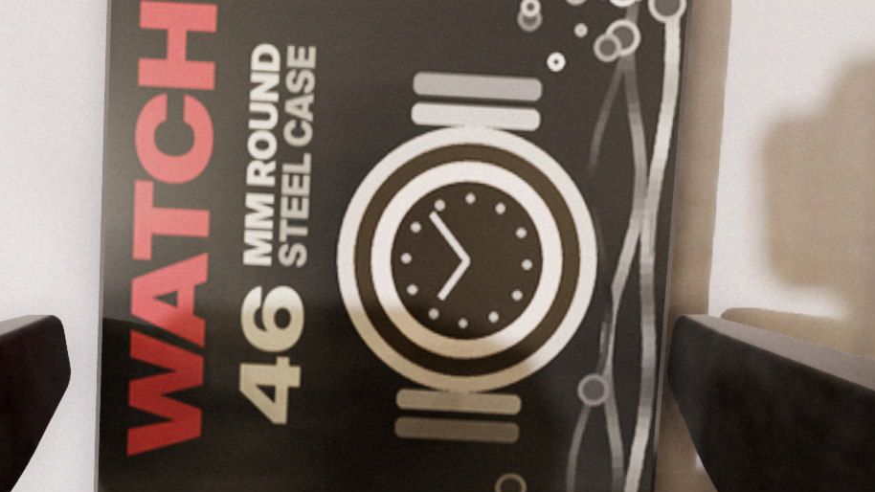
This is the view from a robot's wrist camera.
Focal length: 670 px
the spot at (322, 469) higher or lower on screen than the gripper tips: lower
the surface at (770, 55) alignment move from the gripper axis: right by 2.6 inches, then up by 1.6 inches
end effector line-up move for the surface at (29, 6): left by 2.3 inches, then up by 1.9 inches
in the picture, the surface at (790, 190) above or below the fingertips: above
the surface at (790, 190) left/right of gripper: right
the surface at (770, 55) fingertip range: 3.3 inches
